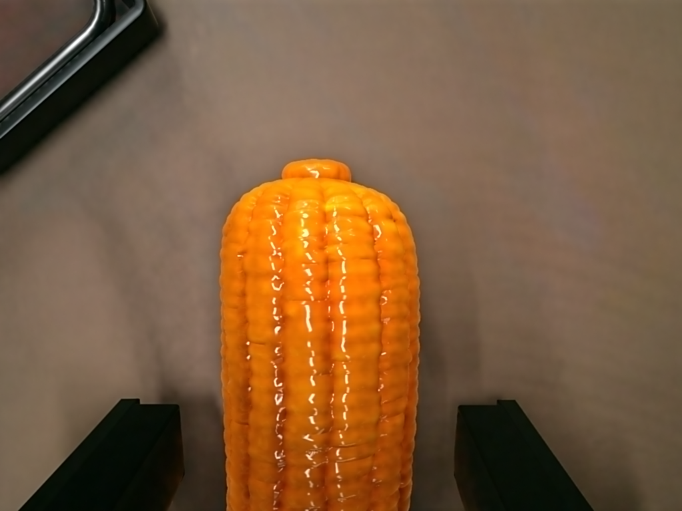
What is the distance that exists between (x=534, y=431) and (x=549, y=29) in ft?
0.372

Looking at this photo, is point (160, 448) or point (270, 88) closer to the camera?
point (160, 448)

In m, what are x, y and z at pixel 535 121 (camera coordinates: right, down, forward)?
(0.058, -0.040, 0.139)

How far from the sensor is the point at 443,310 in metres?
0.138

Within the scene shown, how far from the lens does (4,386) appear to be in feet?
0.443

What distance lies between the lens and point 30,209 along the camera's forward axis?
0.446 ft

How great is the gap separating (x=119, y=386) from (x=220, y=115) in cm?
8.4

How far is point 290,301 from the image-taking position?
0.090 metres

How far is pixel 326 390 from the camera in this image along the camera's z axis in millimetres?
90

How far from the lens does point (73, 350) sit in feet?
0.445

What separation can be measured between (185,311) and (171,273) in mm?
12

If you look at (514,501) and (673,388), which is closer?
(514,501)

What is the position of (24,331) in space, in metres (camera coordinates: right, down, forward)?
(-0.091, 0.022, 0.135)

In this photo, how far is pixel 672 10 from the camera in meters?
0.141

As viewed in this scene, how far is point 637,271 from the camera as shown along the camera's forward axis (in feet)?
0.457

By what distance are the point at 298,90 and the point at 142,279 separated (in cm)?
7.1

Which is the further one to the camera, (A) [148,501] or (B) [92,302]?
(B) [92,302]
